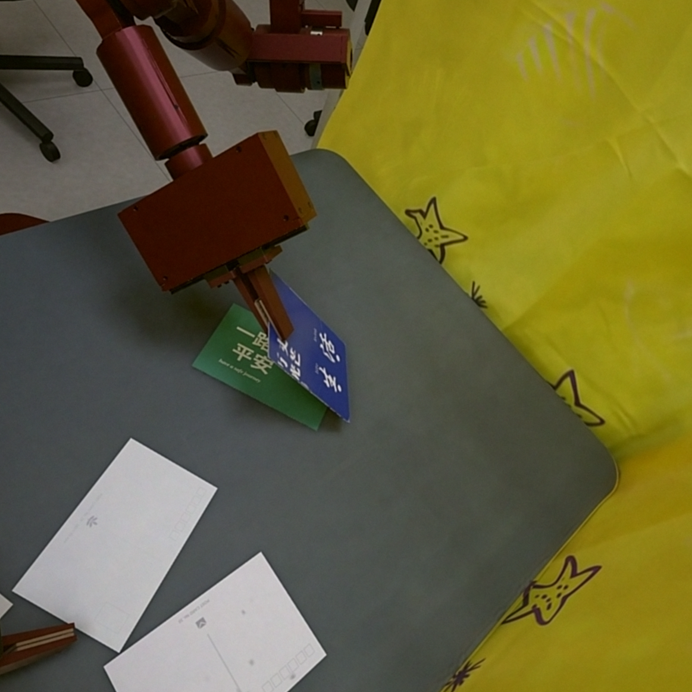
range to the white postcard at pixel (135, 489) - 464 millimeters
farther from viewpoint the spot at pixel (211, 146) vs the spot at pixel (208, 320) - the spot at pixel (211, 146)
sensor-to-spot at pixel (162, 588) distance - 435 millimeters
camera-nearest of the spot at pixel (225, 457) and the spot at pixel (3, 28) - the spot at pixel (225, 457)
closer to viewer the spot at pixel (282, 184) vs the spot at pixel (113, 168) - the spot at pixel (282, 184)
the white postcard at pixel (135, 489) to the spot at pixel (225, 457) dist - 83 millimeters
